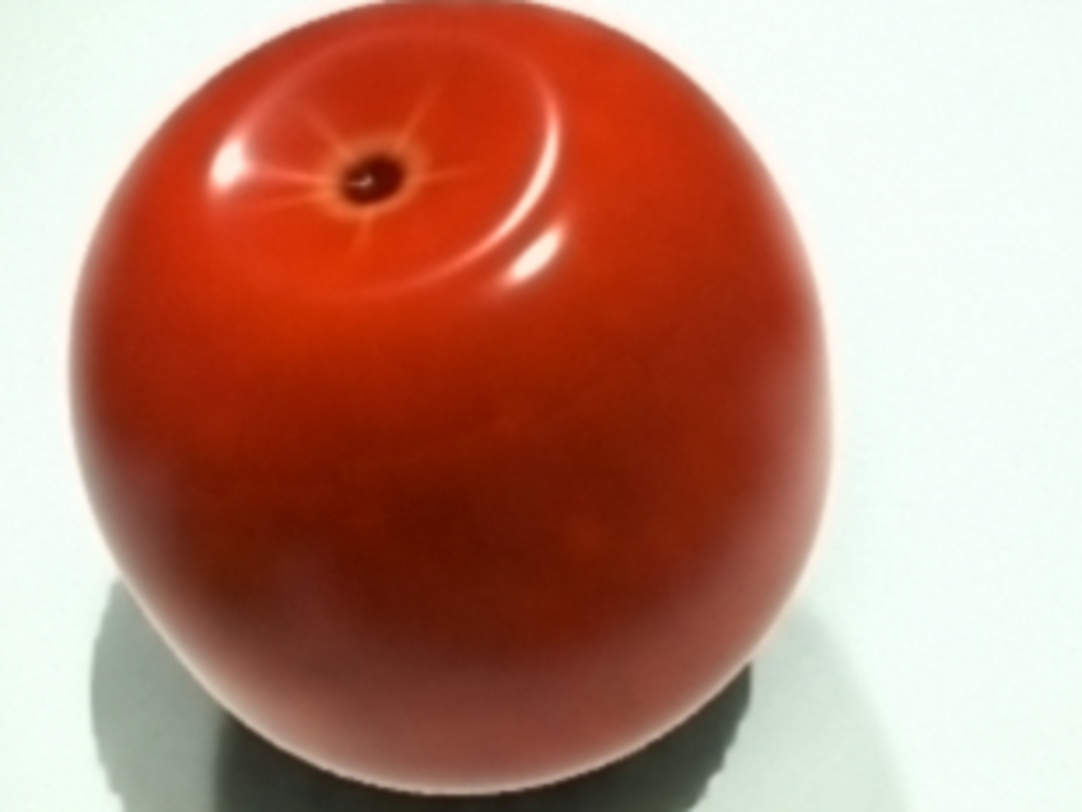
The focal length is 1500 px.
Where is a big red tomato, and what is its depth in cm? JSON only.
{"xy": [383, 306], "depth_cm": 11.8}
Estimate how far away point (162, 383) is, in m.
0.123
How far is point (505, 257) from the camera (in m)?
0.118
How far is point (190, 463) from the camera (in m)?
0.123
